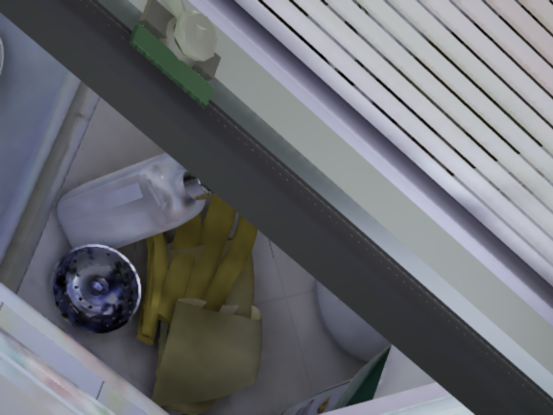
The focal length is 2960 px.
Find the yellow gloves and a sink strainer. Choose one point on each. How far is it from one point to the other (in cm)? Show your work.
Yellow gloves: pixel (219, 364), depth ≈ 270.8 cm
Sink strainer: pixel (97, 273), depth ≈ 266.3 cm
Gap across the image ≈ 13.6 cm
Depth gap = 270.8 - 266.3 = 4.5 cm
Distance = sqrt(gap across the image^2 + depth gap^2) = sqrt(13.6^2 + 4.5^2) = 14.3 cm
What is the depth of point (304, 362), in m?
2.856
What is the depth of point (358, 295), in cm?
189.5
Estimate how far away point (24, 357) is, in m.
2.207
